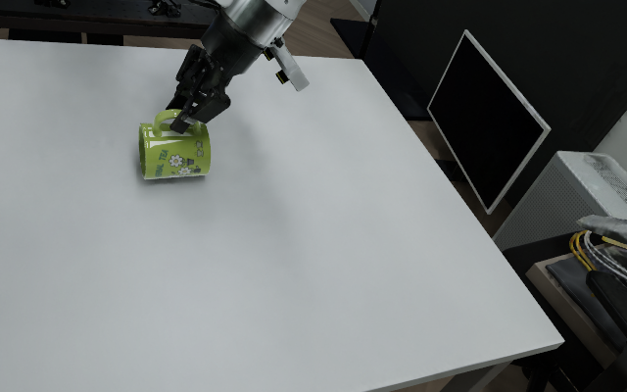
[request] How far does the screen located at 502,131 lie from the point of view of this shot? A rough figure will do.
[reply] About 181 centimeters.
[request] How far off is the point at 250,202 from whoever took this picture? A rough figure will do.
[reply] About 76 centimeters.
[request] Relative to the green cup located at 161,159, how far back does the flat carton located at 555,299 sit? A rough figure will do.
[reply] About 42 centimeters.
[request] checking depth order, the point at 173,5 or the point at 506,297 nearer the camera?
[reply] The point at 506,297.
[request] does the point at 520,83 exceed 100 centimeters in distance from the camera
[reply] Yes.
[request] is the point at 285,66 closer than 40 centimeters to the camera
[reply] No.
